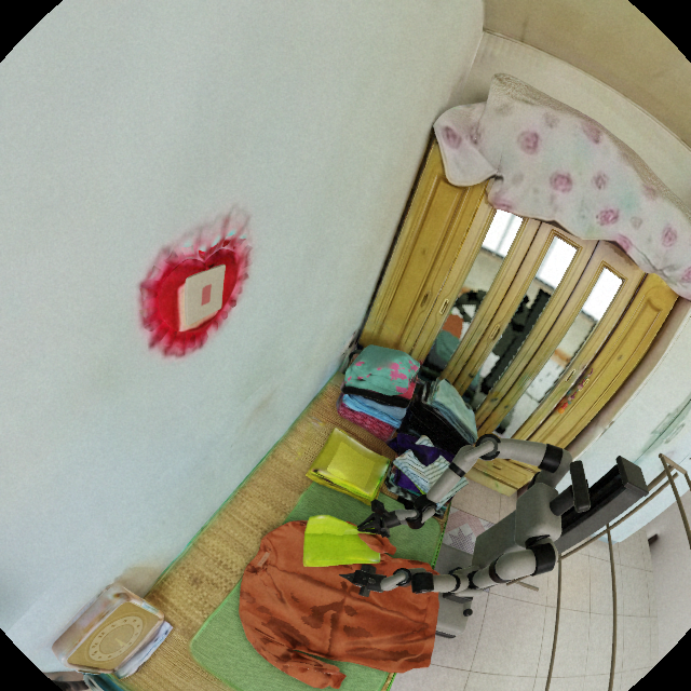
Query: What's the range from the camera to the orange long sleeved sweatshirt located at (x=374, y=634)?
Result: Roughly 0.701 meters.
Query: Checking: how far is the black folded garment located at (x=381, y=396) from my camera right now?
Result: 1.409 meters from the camera.
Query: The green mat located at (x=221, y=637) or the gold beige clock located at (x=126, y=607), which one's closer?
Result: Pretty sure it's the gold beige clock.
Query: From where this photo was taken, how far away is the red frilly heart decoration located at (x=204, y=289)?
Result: The depth is 0.433 meters.
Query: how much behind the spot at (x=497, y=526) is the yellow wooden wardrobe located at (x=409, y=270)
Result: 0.592 meters, approximately.
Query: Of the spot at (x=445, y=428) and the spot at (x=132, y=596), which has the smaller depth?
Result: The spot at (x=132, y=596), I think.
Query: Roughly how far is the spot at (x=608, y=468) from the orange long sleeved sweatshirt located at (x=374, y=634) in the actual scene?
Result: Somewhere around 1.708 meters.
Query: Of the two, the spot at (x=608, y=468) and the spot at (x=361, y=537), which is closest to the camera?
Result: The spot at (x=361, y=537), by the look of it.
